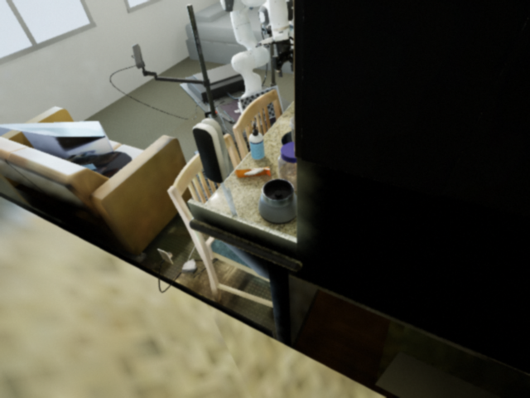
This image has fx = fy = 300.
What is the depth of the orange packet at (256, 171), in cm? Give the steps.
True span ≈ 16.0 cm
Endpoints: (235, 173), (269, 171)
Span in pixels = sqrt((269 - 235)^2 + (173 - 171)^2) = 34 px
Depth = focal length * true span / span in pixels = 300 * 16.0 / 34 = 141.2 cm
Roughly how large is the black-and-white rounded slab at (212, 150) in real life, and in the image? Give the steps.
True span ≈ 20.7 cm
Endpoints: (203, 119), (222, 183)
Span in pixels = sqrt((222 - 203)^2 + (183 - 119)^2) = 67 px
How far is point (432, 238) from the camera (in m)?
0.703
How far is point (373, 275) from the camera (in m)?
0.910
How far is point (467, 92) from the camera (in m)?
0.469
